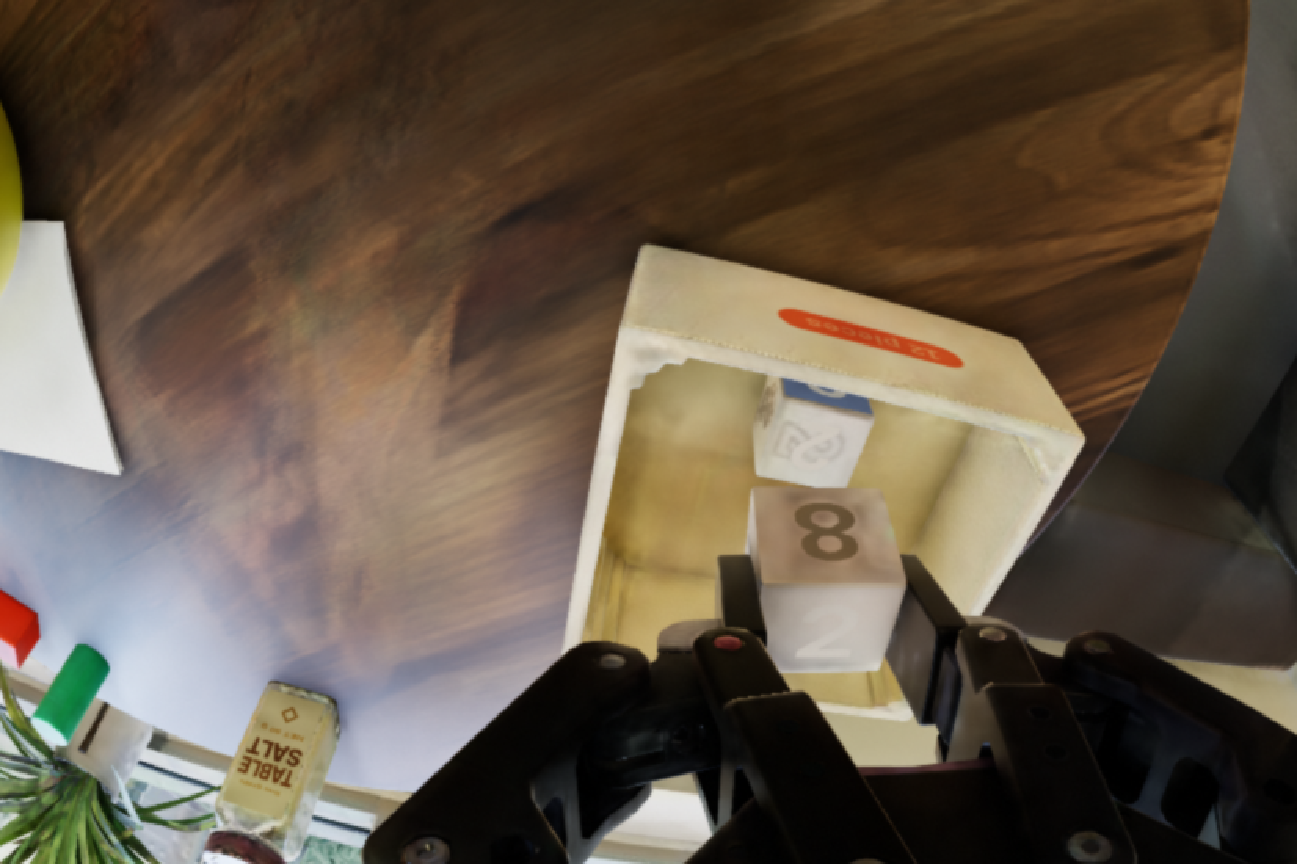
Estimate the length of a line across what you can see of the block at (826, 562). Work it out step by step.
Actual size ≈ 4.0 cm
Edge pixels: (826, 488), (826, 672)
Size in the image = 672 - 488 = 184 px
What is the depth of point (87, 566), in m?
0.33
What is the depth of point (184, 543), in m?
0.32
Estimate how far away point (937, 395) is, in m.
0.19
